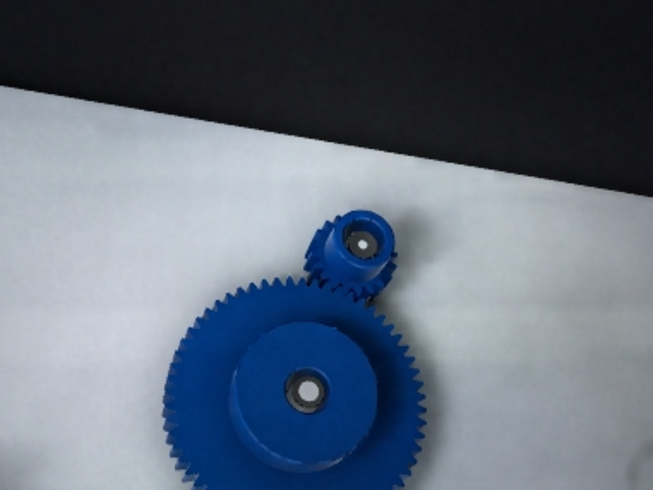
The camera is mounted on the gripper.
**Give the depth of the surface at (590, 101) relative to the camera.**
30.3cm

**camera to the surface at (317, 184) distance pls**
26.3cm

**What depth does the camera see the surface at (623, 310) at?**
26.8cm

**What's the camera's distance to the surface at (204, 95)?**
27.4cm

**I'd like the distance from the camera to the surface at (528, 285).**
26.5cm

